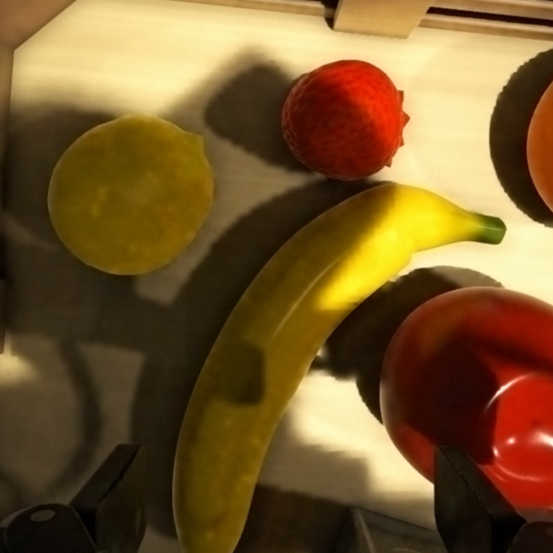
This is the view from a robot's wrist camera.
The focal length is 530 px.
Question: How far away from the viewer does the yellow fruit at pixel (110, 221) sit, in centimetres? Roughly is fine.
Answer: 17 centimetres

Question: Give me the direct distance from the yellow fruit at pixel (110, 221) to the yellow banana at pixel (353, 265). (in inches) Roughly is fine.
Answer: 3 inches

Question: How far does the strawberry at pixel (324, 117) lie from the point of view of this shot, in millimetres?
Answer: 173 millimetres

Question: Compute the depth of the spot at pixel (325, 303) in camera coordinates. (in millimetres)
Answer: 189 millimetres

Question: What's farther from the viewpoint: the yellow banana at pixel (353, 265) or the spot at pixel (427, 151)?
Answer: the spot at pixel (427, 151)

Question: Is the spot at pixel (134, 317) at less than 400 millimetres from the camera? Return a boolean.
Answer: true

